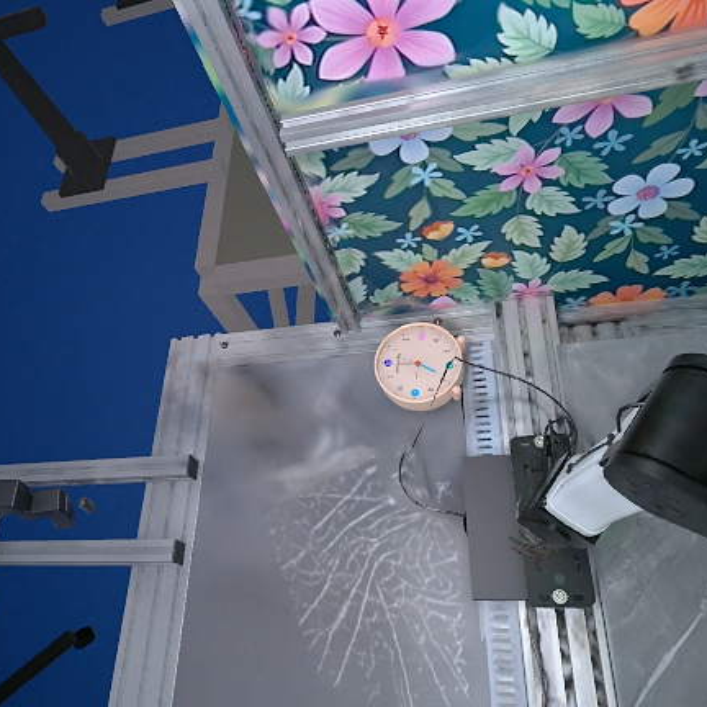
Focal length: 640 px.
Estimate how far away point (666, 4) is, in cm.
54.4
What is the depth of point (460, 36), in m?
0.578
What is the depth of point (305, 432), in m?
0.924
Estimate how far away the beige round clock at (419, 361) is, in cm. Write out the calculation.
Actual span ≈ 12.5 cm
Edge pixels: (419, 322), (419, 410)
Span in the image = 410 - 322 = 88 px
Depth = focal length * actual span / span in the image = 640 * 12.5 / 88 = 90.9 cm
